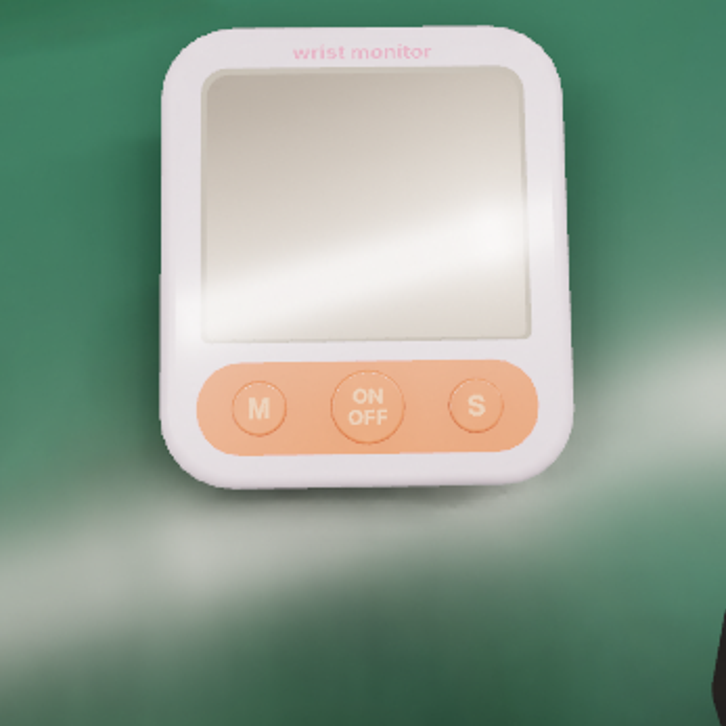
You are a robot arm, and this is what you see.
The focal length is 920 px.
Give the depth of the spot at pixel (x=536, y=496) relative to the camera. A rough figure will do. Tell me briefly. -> Close to 0.17m.
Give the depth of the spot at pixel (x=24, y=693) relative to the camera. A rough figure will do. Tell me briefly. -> Close to 0.17m.
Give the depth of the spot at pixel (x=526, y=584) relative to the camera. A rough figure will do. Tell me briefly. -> Close to 0.17m.
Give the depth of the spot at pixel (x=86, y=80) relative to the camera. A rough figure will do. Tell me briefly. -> Close to 0.19m.
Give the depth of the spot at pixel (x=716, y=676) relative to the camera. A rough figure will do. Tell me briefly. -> Close to 0.11m.
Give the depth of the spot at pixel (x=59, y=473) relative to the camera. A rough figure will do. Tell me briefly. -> Close to 0.17m.
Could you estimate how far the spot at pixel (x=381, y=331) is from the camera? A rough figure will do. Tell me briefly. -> About 0.15m.
